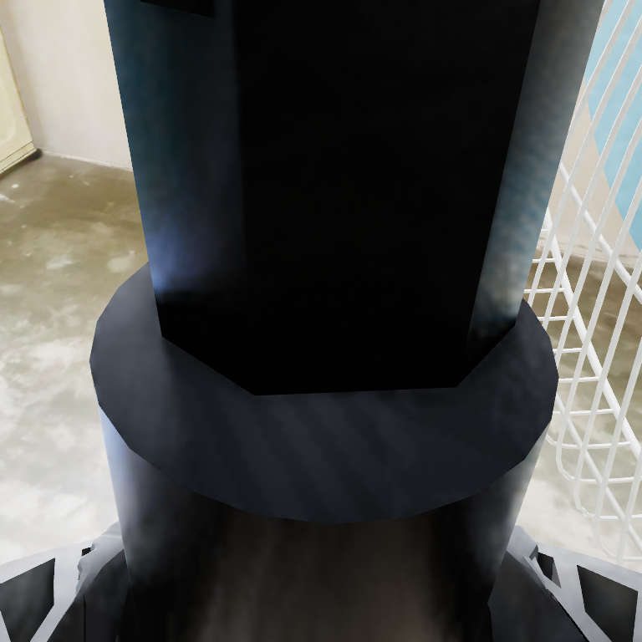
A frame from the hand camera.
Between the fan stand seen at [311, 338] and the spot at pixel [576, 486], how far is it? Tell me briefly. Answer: Just about 135 mm.
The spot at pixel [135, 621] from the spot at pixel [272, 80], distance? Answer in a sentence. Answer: That's roughly 74 mm.
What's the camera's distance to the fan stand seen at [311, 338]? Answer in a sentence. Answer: That's 51 mm.
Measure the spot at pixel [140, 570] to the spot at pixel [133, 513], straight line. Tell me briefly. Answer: Approximately 9 mm.
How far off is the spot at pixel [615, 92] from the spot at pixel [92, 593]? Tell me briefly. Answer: 210 mm
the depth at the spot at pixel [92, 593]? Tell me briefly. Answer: About 79 mm.
